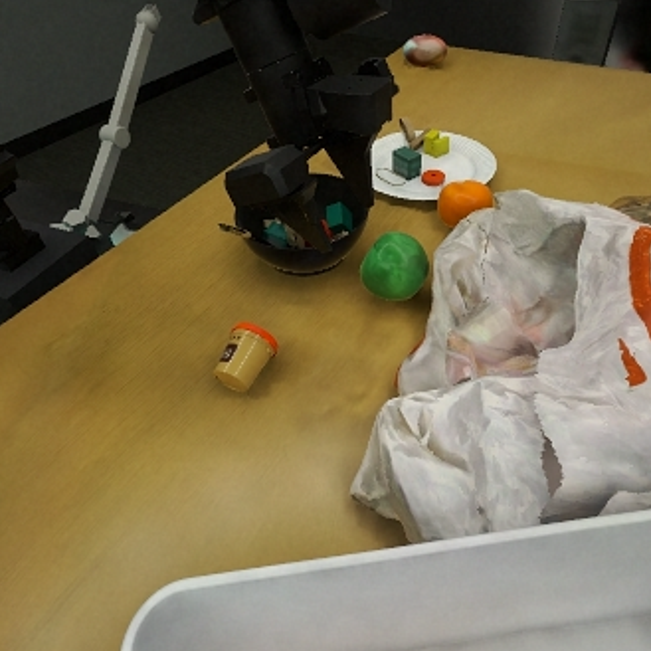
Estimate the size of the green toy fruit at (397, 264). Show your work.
Real size ≈ 8.1 cm
Opposite edges: (376, 296), (415, 238)
Size in the image = sqrt((415 - 376)^2 + (296 - 238)^2) = 70 px
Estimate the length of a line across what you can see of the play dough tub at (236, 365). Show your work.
Real size ≈ 5.9 cm
Opposite edges: (230, 387), (257, 334)
Size in the image = sqrt((257 - 230)^2 + (387 - 334)^2) = 59 px
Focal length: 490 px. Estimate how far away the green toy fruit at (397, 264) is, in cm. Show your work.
Distance = focal length * real size / size in the image = 490 * 8.1 / 70 = 56.7 cm
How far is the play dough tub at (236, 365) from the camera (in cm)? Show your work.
Distance = focal length * real size / size in the image = 490 * 5.9 / 59 = 49.0 cm
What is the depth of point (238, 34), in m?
0.374
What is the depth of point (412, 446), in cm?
37.9
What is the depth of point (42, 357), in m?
0.543
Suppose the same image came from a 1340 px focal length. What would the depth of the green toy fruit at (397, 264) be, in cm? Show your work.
Distance = focal length * real size / size in the image = 1340 * 8.1 / 70 = 155.1 cm
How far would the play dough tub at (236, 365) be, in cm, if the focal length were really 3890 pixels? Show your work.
Distance = focal length * real size / size in the image = 3890 * 5.9 / 59 = 389.0 cm
